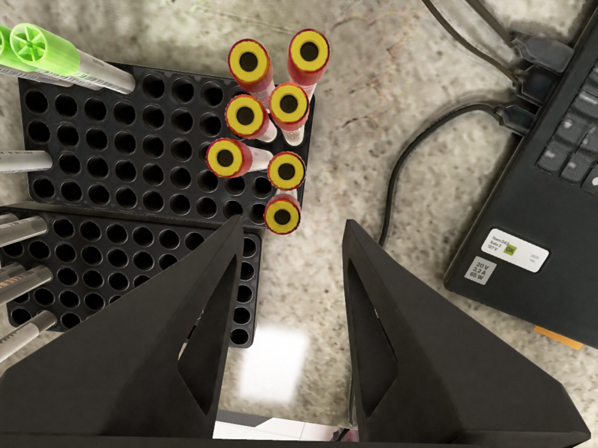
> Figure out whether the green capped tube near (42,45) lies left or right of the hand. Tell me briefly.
For the green capped tube near (42,45), it's left.
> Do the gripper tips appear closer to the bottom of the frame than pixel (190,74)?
Yes.
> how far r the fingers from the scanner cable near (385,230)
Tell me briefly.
It's 0.129 m.
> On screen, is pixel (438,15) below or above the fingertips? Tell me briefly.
In the picture, pixel (438,15) is above the fingertips.
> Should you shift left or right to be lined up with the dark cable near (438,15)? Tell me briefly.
My answer: right.
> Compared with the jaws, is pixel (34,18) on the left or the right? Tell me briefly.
Left for pixel (34,18).
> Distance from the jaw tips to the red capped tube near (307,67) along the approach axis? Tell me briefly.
About 0.030 m along the axis.
